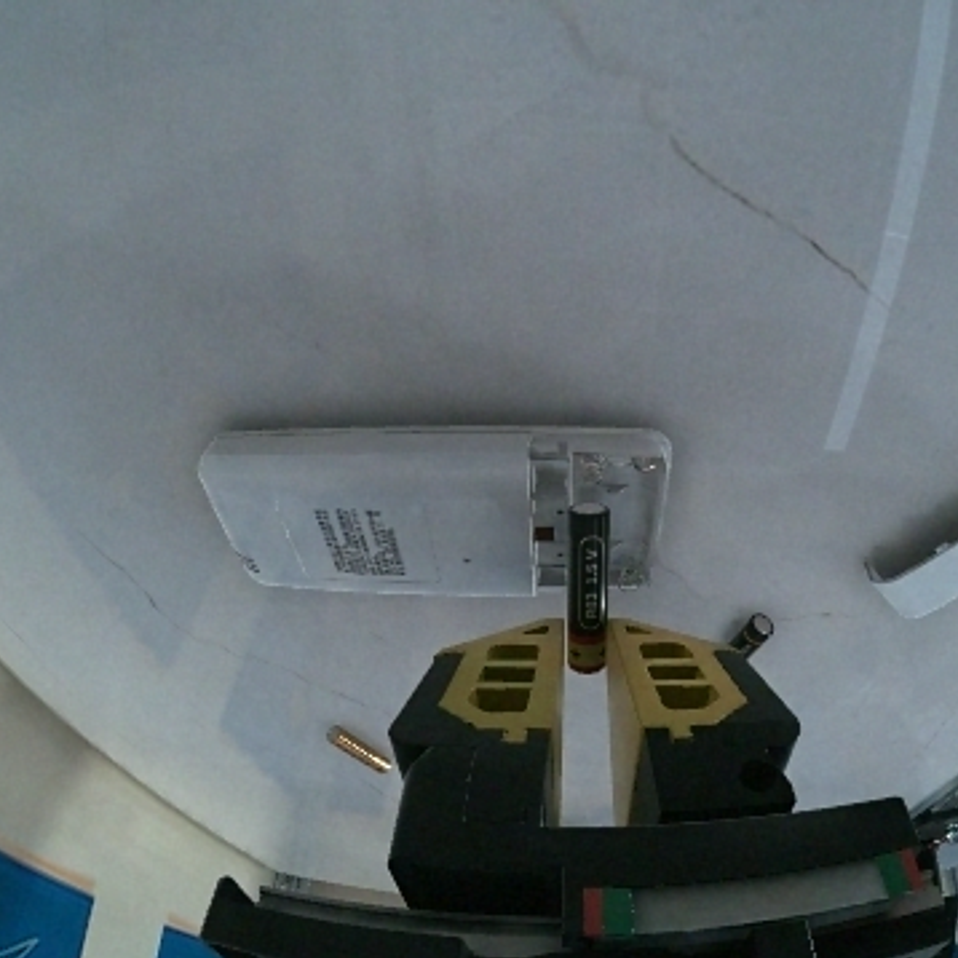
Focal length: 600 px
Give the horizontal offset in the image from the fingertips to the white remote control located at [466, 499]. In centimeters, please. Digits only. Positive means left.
+3.0
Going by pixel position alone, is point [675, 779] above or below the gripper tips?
below
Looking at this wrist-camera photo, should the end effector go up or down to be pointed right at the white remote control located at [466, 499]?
up
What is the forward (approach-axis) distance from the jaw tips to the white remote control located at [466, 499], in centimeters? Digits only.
0.6
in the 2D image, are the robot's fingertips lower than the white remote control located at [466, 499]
yes
